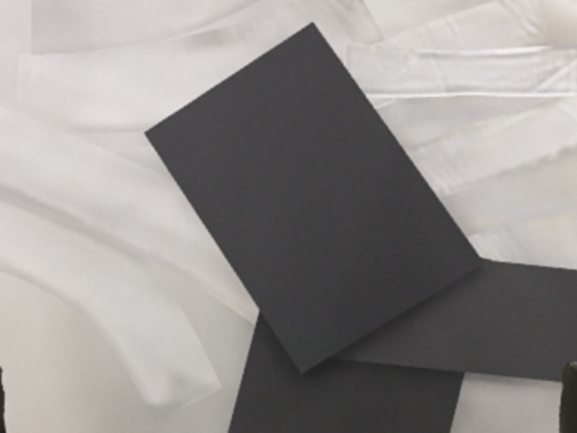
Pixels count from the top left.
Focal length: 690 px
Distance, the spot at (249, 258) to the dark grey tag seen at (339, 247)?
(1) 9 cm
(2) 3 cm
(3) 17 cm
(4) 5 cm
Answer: 2
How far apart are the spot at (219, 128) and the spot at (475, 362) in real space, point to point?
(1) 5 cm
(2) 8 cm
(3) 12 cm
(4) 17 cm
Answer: 3
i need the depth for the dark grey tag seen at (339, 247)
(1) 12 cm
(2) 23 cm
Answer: 2
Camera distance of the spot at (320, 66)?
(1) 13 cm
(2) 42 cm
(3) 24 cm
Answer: 3
